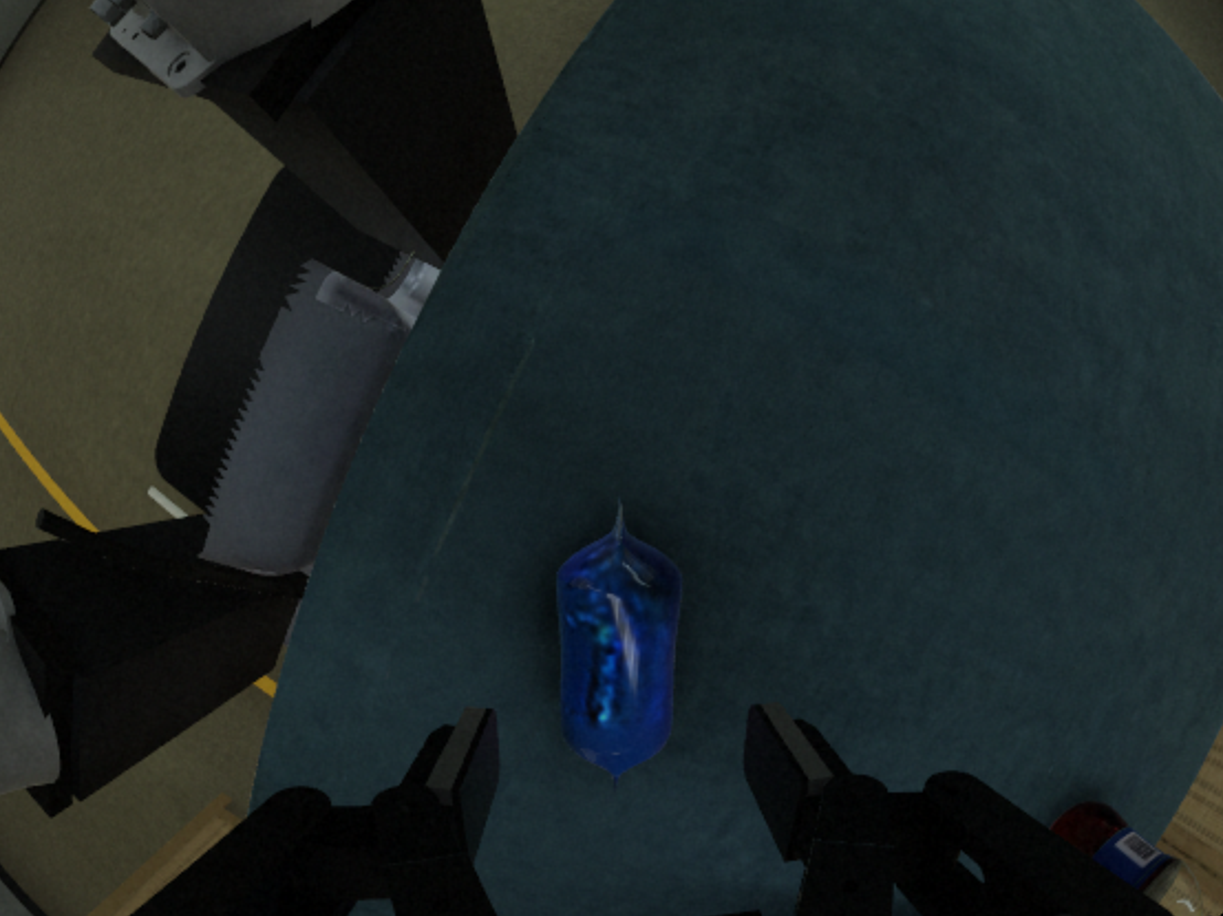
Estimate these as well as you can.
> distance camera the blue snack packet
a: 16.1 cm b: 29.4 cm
a
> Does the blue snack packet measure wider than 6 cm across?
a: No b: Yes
a
